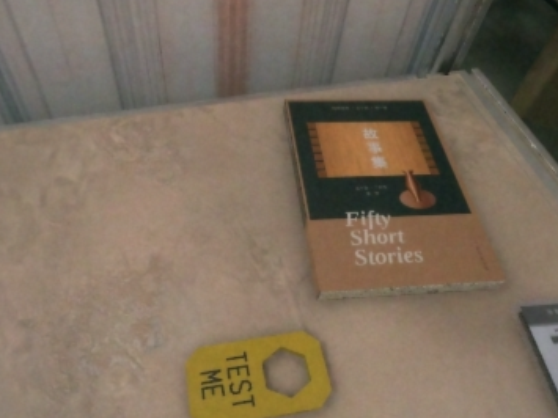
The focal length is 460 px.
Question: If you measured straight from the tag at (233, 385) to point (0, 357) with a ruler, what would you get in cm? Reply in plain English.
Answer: Straight line: 14.7 cm.

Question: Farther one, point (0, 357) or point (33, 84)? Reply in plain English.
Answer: That would be point (33, 84).

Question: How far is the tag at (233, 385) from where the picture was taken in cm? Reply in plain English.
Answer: Roughly 28.1 cm.

